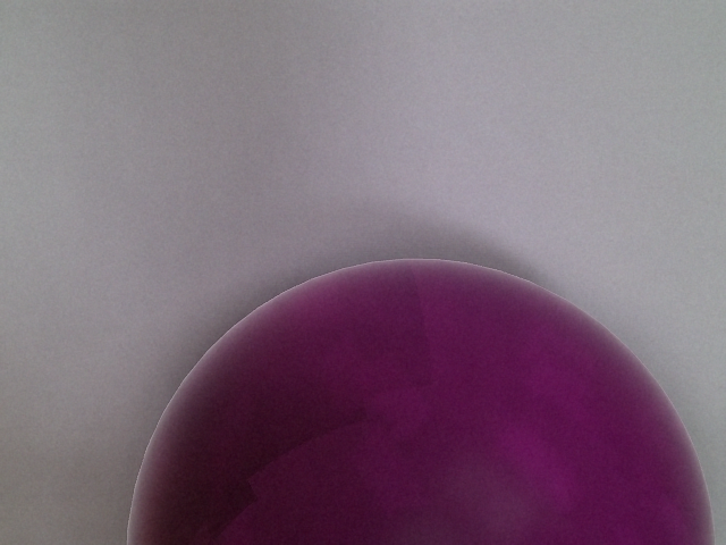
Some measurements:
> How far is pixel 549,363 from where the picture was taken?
8.6 cm
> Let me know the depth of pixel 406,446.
7.9 cm
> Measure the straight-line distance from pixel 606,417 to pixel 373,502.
2.6 cm
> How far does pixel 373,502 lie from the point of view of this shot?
7.8 cm
